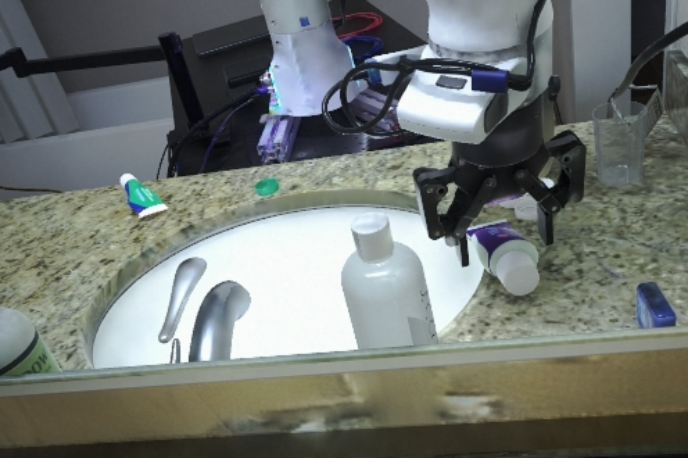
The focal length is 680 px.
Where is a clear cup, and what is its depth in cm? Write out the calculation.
Pixel: (624, 136)
Edges: (620, 101), (620, 187)
Size in the image = 187 − 101 = 86 px
Physical size ≈ 8.9 cm
Distance from the camera = focal length × physical size / size in the image = 680 × 8.9 / 86 = 70.4 cm
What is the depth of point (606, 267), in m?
0.614
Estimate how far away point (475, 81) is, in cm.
43.1
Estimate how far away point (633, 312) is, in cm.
55.9
